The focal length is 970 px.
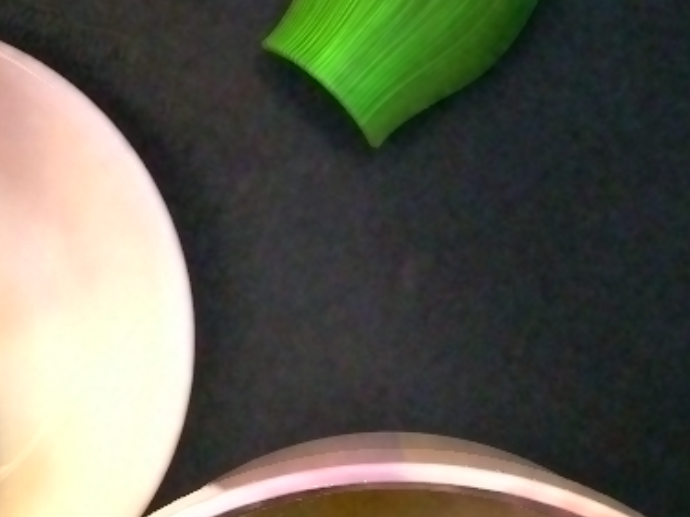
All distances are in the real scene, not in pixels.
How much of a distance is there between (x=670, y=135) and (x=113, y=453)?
0.105 meters

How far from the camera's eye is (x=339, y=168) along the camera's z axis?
164 mm

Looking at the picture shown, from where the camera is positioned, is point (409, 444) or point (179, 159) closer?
point (409, 444)

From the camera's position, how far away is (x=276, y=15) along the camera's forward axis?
0.540 ft

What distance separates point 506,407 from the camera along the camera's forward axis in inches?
6.42

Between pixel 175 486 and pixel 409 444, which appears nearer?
pixel 409 444

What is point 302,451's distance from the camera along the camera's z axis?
139 mm

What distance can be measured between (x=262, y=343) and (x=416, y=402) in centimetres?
2.8

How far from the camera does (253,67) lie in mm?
165

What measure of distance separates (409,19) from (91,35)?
54 millimetres

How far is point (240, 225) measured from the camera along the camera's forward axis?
16.5cm

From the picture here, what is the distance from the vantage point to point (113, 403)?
0.158 m

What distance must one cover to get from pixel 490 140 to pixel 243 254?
45 millimetres

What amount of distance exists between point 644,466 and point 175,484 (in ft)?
0.261

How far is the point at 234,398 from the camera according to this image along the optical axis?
0.165m

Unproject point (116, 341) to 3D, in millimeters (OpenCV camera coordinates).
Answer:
(-37, 13, 158)

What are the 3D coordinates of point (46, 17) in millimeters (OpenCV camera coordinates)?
(-50, -40, 166)

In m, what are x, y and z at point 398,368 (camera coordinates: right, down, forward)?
(0.009, 0.019, 0.164)

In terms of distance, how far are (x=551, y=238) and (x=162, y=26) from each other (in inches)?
2.91

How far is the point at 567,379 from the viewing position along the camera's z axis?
16.3 cm
